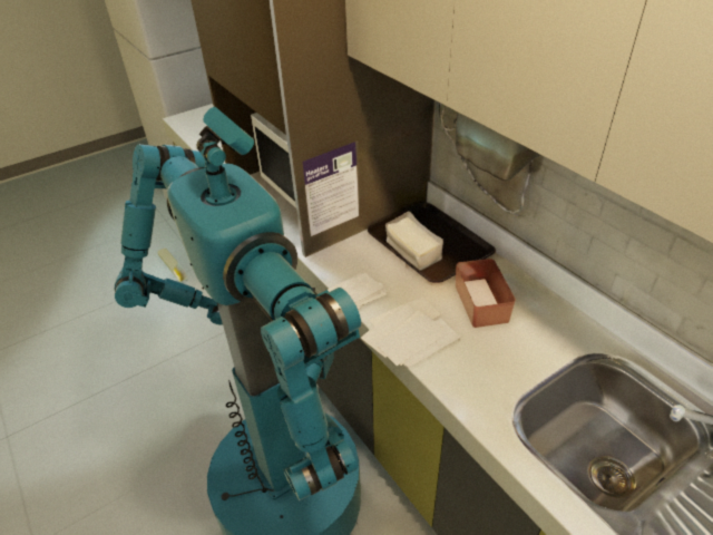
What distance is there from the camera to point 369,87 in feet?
5.925

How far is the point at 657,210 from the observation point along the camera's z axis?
1033mm

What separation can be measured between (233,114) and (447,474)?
5.162 feet

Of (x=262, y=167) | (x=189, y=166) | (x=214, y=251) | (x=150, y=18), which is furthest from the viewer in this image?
(x=150, y=18)

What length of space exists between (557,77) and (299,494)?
3.333 feet

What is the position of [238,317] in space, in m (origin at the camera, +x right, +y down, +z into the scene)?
(-0.300, 0.127, 1.442)

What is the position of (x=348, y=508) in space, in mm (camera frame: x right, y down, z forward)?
(-29, 848, 1986)

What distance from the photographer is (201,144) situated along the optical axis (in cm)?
121.9

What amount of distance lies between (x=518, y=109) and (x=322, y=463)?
87.7 cm

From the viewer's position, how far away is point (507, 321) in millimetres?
1757

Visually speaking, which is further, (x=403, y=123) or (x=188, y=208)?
(x=403, y=123)

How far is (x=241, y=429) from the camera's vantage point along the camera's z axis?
2.210 meters

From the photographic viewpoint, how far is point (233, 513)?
1.959 meters

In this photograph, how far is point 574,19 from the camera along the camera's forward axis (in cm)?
102.0

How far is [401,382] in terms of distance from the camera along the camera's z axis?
177.7 cm

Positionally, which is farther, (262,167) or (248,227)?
(262,167)

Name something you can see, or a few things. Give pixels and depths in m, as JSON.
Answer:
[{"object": "white paper towel", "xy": [361, 292], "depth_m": 1.878}, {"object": "reddish-brown box", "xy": [496, 313], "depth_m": 1.722}]

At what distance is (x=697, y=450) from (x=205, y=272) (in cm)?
131.0
